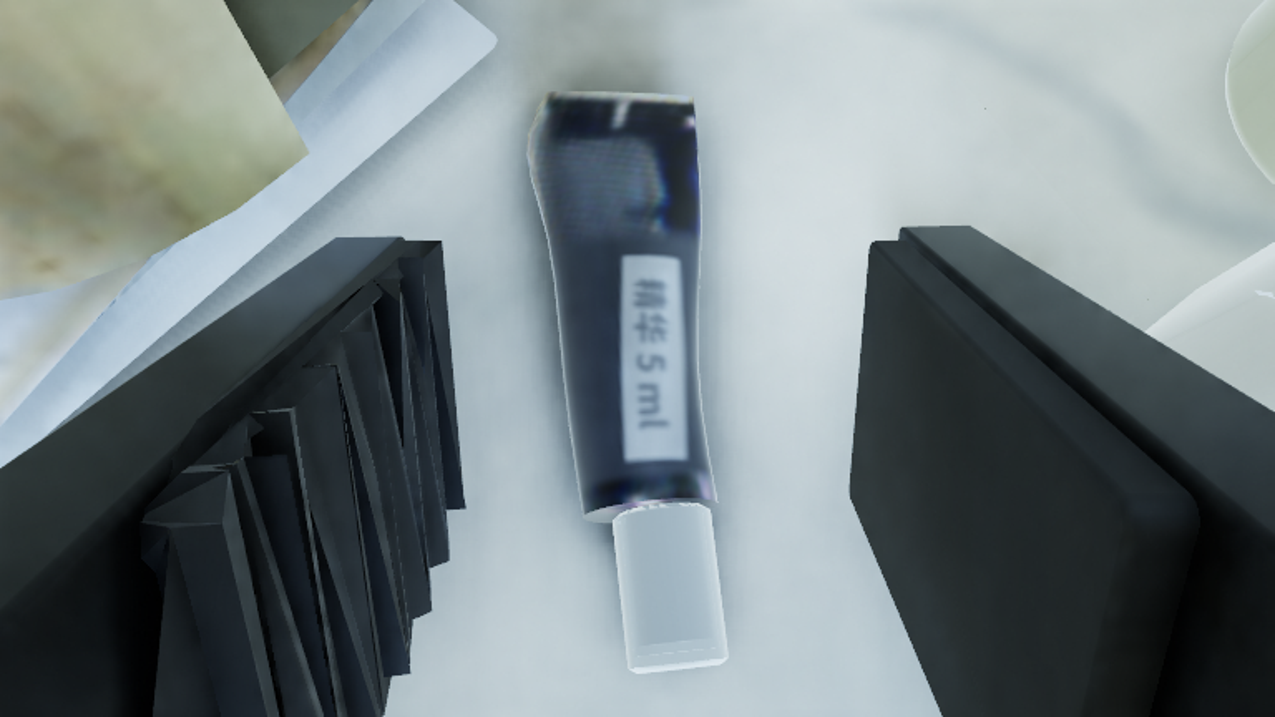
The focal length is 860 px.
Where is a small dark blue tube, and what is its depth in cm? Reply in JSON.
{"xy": [626, 241], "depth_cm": 12.1}
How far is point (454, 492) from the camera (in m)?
0.09
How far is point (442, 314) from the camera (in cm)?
8.0
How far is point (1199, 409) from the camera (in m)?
0.04
